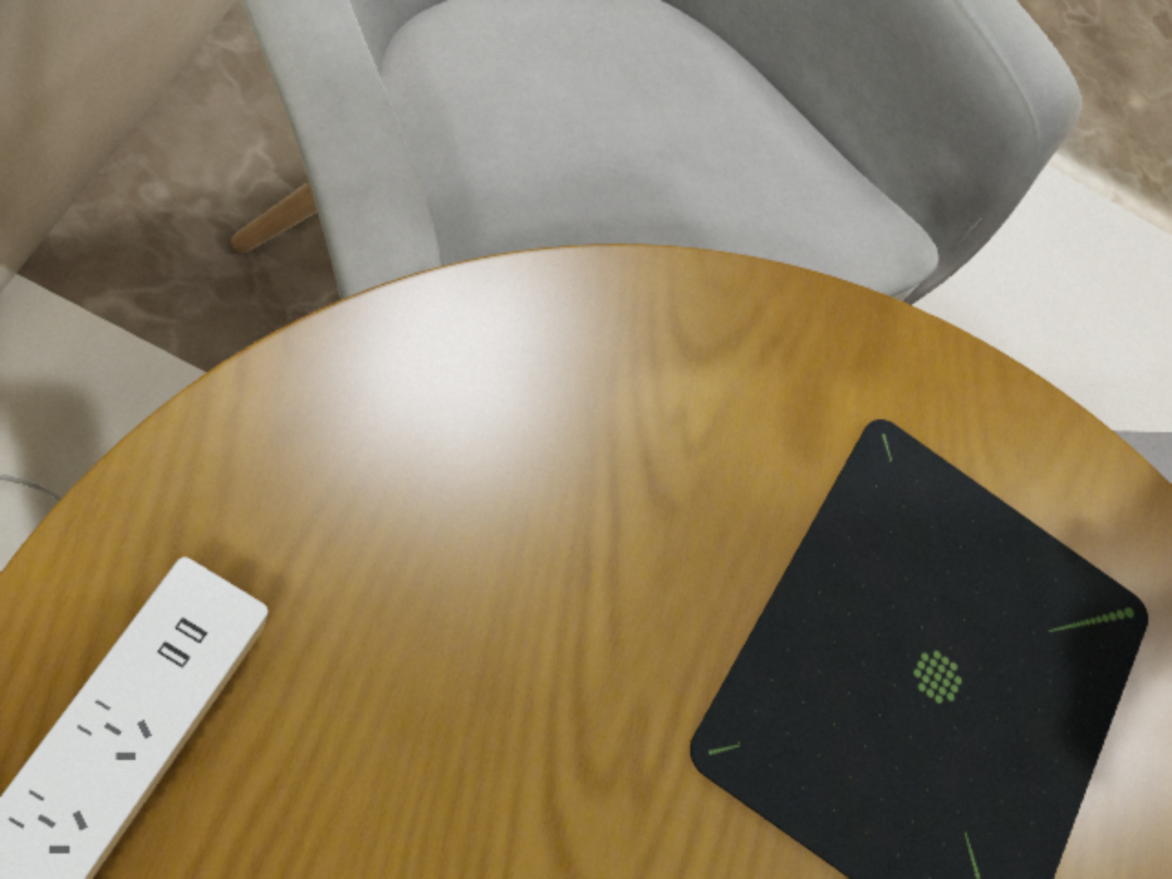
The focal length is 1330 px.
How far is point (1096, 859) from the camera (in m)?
0.719
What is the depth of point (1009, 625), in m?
0.761
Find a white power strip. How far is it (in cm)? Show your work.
Location: (83, 753)
Edge pixels: (73, 700), (170, 767)
Apparent span = sqrt((170 - 73)^2 + (767 - 700)^2) = 118 px
Physical span: about 5.1 cm
Distance from the camera = focal length * physical span / apparent span = 1330 * 5.1 / 118 = 57.5 cm
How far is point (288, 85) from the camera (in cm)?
92.8
